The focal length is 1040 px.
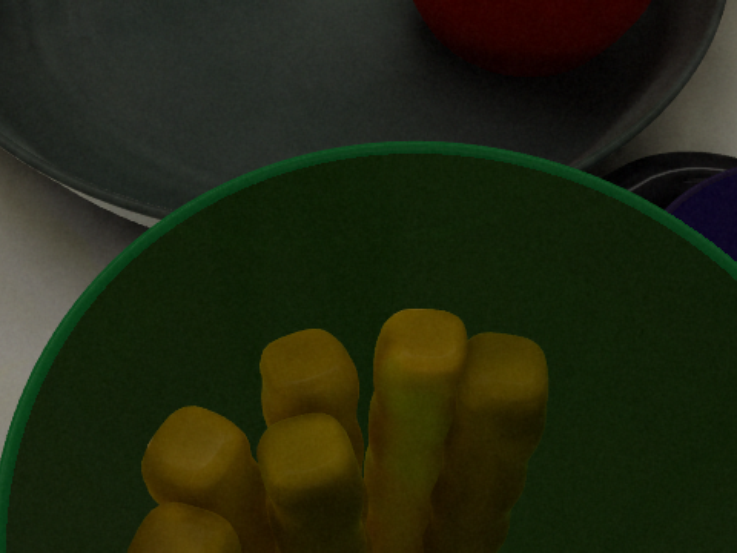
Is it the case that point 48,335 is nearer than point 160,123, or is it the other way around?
point 48,335

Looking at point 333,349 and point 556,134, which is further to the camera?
point 556,134

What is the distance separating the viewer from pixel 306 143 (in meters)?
0.302

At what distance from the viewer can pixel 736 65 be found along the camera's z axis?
33.5 centimetres

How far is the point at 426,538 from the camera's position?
151mm

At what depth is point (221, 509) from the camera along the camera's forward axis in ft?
0.385

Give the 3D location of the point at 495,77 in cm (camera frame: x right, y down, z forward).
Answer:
(3.9, -6.1, 31.9)

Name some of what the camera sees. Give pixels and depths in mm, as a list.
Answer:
- toy chip (310, 456): 117 mm
- yellow toy fry (512, 395): 122 mm

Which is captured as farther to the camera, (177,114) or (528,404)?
(177,114)

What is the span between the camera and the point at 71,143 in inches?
11.68

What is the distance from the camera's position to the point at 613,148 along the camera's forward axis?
0.871ft

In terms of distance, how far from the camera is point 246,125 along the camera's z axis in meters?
0.305

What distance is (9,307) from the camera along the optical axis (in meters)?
0.275

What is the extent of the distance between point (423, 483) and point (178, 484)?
0.127 ft

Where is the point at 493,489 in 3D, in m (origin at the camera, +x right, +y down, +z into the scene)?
(0.016, 0.027, 0.134)

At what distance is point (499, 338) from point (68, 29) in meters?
0.239

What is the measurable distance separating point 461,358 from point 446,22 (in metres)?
0.196

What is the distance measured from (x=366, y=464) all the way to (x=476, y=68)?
0.651 ft
